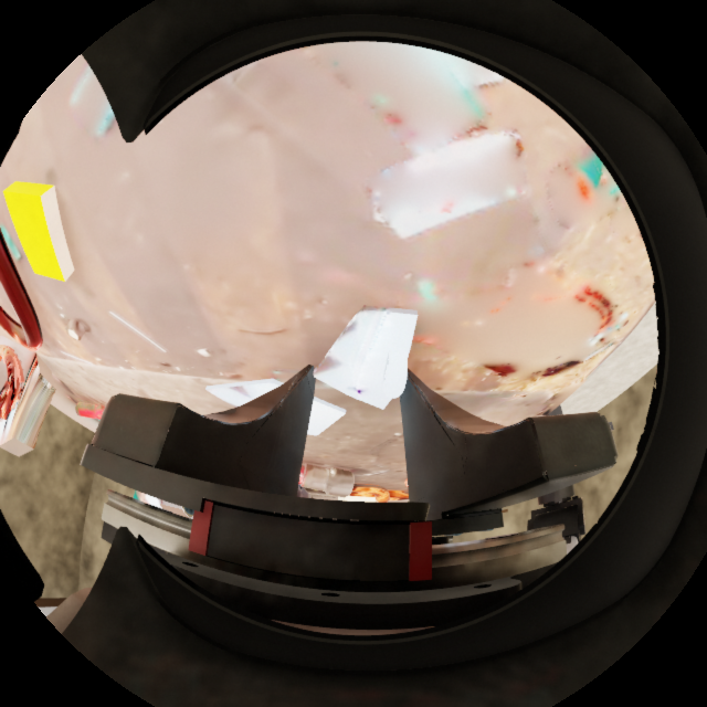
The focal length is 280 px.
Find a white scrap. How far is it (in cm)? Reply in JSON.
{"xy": [382, 370], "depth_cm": 14.1}
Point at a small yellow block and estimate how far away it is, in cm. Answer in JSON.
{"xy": [52, 264], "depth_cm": 7.4}
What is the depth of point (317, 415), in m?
0.199
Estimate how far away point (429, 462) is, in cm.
8.9
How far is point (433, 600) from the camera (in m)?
0.022
